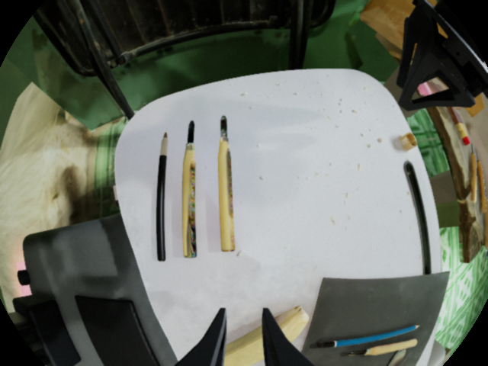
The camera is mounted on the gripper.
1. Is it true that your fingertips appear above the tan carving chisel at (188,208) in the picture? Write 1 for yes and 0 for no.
0
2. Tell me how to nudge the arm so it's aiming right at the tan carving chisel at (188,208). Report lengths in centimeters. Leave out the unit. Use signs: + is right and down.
(-5.0, -4.2)
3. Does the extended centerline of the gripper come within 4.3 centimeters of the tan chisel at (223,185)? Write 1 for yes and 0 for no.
0
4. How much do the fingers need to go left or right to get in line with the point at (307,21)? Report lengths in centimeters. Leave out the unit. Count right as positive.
+12.2
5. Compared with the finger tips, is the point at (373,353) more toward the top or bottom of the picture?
bottom
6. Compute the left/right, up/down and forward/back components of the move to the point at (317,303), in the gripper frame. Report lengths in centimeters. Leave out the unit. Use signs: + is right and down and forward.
(+7.2, +4.7, +3.8)
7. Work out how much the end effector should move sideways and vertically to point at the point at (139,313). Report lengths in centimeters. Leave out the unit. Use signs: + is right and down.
(-15.4, +13.1)
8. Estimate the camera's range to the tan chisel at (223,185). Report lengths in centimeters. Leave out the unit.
16.5
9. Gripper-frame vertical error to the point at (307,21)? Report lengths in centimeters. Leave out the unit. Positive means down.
-34.1
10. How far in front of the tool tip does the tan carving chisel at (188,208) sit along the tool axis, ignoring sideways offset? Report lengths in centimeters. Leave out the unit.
7.6
